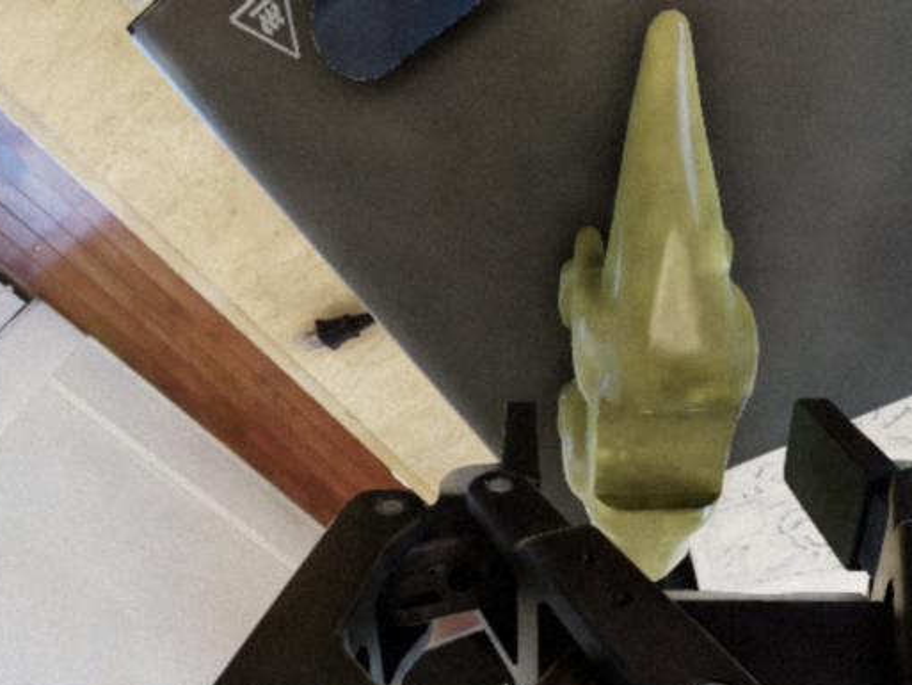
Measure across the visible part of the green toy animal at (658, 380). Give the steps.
Real span ≈ 14.0 cm
Edge pixels: (658, 14), (658, 579)
Apparent span = 579 - 14 = 565 px
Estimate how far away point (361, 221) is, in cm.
19.0
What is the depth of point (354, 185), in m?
0.184
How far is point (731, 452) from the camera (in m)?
0.239
